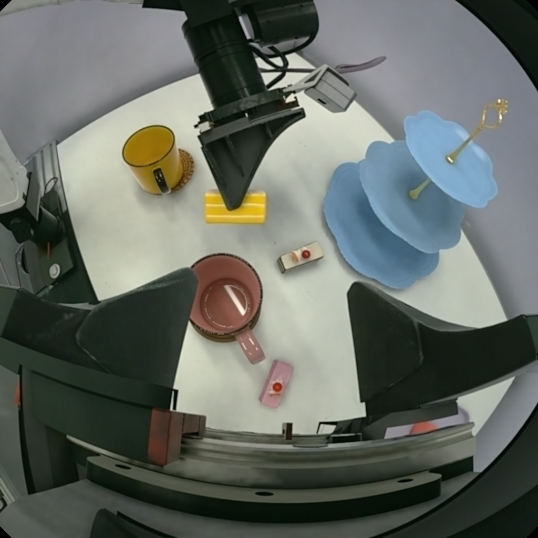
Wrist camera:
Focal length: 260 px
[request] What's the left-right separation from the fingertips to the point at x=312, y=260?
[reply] 5.5 cm to the right.
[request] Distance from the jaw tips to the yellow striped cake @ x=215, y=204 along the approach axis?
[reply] 11.7 cm.
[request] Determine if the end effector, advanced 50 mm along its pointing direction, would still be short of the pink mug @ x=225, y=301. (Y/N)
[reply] Y.
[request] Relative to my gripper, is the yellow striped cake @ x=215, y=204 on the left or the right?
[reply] Left.
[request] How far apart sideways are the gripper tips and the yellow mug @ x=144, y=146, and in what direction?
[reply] 23.5 cm to the left.
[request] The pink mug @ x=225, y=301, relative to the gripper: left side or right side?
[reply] Left.
